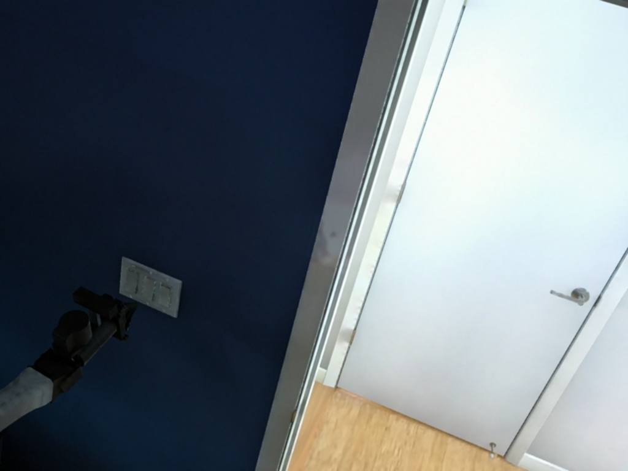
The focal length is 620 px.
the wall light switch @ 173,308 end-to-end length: 0.16 m.
